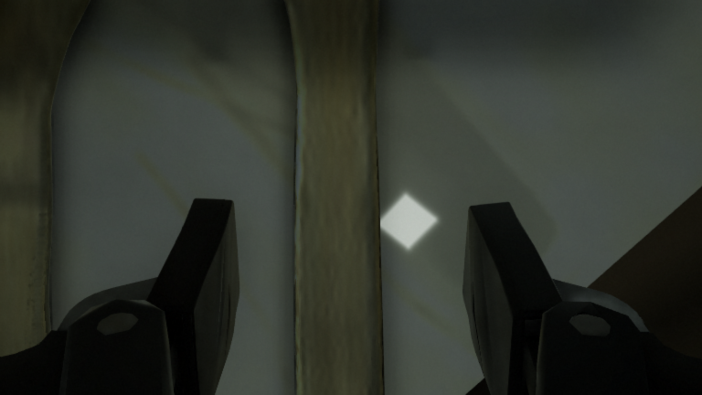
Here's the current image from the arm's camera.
The Euclidean distance from the gripper fingertips to the wooden spatula located at x=347, y=336 is 7.6 cm.
The lateral move that lines the hand up with the point at x=443, y=37 is 2.3 cm to the right.
The left/right displacement of the point at x=538, y=1 relative to the tool tip is 4.6 cm to the right.
